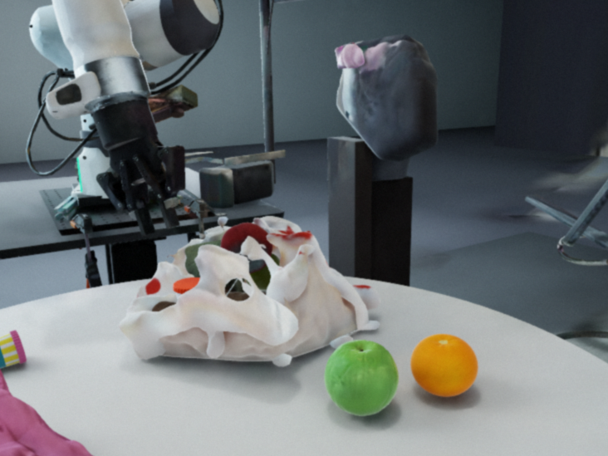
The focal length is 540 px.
nearest to cam (the green toy fruit near (365, 387)|the grey faceted slab near (373, 71)): the green toy fruit
point-to-point distance the dark grey equipment near (252, 174)–the orange fruit near (456, 359): 807 millimeters
range the green toy fruit near (365, 387) to the grey faceted slab near (373, 71): 1408 millimeters
pixel (210, 326) ↔ pixel (46, 12) distance: 784 millimeters
range to the orange fruit near (456, 359): 574 millimeters
camera range to pixel (54, 193): 1350 millimeters
pixel (343, 249) → pixel (54, 193) length: 1068 millimeters
the dark grey equipment near (252, 174) distance from viewpoint: 1283 millimeters
